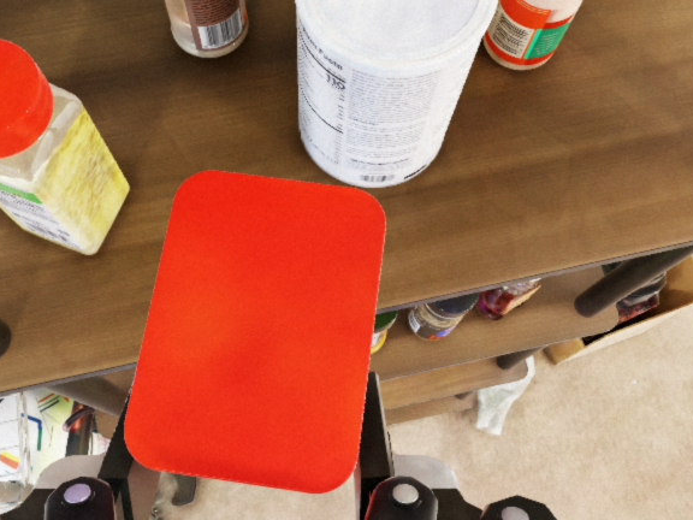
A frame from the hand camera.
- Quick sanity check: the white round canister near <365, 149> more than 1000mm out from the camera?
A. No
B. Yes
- A
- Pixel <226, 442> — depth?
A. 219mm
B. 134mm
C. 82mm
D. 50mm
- B
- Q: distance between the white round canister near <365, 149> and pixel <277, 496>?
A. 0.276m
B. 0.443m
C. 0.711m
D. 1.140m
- D
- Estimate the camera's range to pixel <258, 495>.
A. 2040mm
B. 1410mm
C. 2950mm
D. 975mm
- B
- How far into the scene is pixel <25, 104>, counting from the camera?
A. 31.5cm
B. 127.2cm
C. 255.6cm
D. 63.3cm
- A
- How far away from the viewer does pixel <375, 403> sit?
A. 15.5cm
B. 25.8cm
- A
